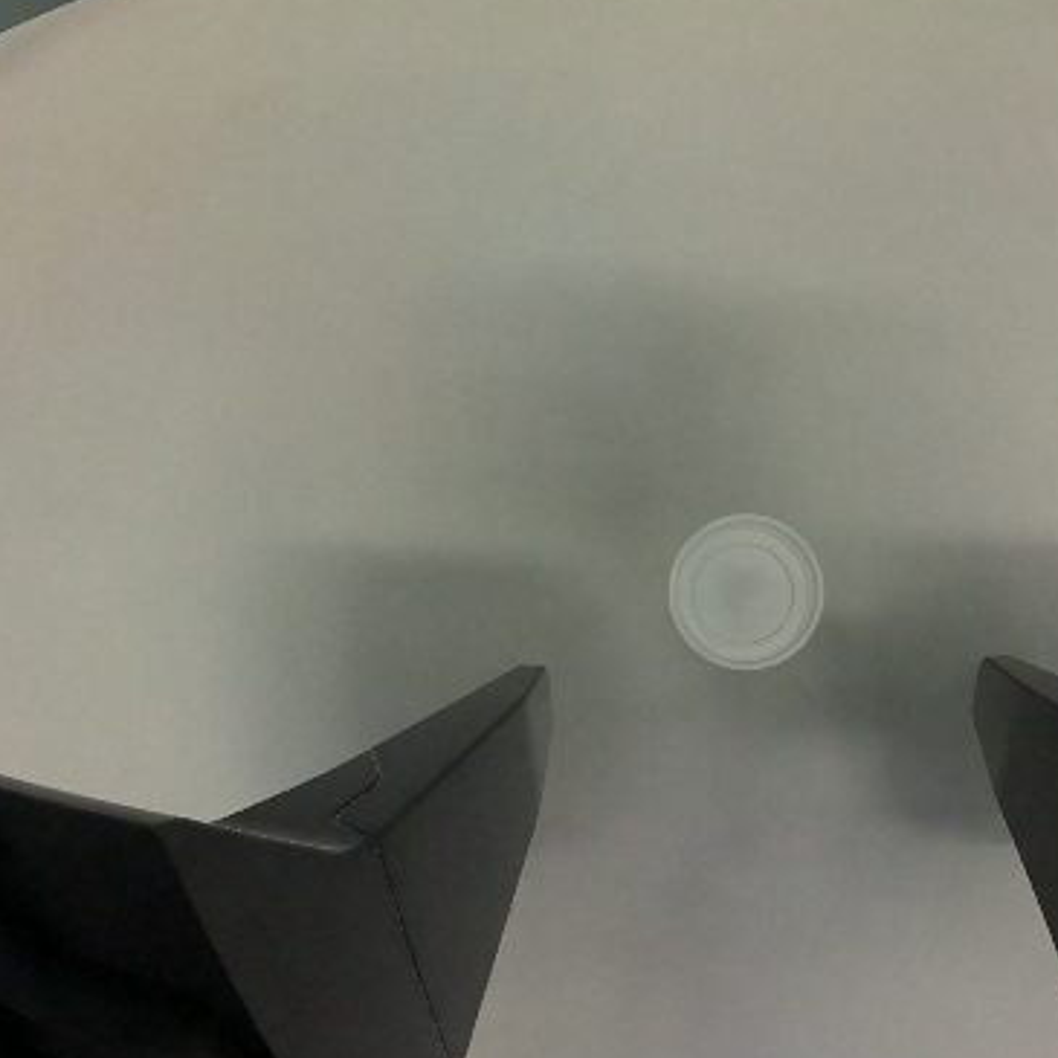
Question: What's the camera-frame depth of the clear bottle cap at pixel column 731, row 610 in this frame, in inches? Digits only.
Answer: 6.1

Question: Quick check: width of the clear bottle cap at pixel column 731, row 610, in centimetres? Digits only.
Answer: 3.0

